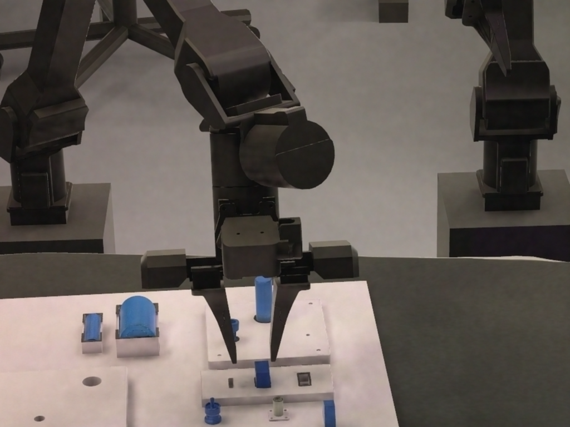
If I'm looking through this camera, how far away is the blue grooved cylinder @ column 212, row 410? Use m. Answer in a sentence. Measured from the camera, the blue grooved cylinder @ column 212, row 410 is 1.70 m away.
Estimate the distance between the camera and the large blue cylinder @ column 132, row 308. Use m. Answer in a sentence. The large blue cylinder @ column 132, row 308 lies at roughly 1.84 m from the camera.
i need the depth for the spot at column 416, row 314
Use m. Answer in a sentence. Measured from the camera, the spot at column 416, row 314 is 1.90 m away.
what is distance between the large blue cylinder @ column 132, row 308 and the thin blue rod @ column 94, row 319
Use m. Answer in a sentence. The distance separating the large blue cylinder @ column 132, row 308 and the thin blue rod @ column 94, row 319 is roughly 0.04 m.
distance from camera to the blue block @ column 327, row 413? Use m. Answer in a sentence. The range from the camera to the blue block @ column 327, row 413 is 1.68 m.
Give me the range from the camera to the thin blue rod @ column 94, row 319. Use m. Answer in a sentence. The camera sees the thin blue rod @ column 94, row 319 at a depth of 1.86 m.
